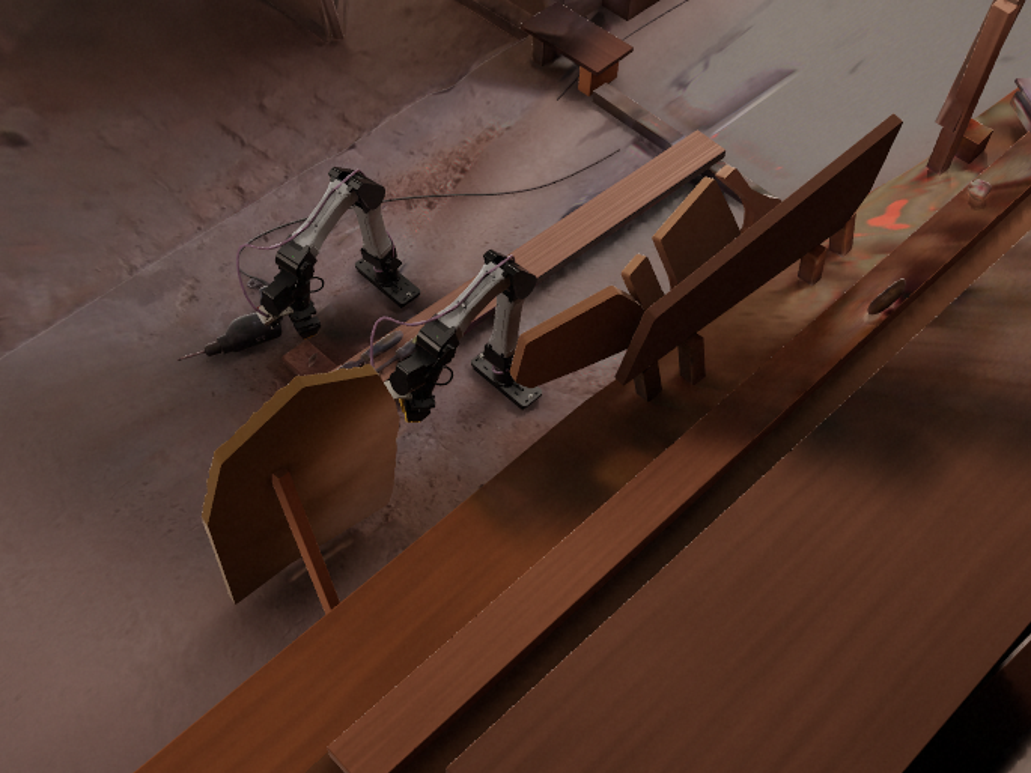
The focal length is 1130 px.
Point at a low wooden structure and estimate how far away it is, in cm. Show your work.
Position in the image: (568, 33)
Endpoints: (527, 19), (617, 75)
Span in the image = √((617 - 527)² + (75 - 19)²) = 106 px
Physical span ≈ 32.8 cm
Depth = focal length × physical span / span in the image = 1130 × 32.8 / 106 = 349.7 cm
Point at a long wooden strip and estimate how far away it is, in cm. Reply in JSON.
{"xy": [626, 193], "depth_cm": 319.3}
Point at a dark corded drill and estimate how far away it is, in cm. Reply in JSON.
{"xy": [241, 330], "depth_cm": 290.8}
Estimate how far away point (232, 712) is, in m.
1.954
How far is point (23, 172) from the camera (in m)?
3.361
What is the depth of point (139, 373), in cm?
290.3
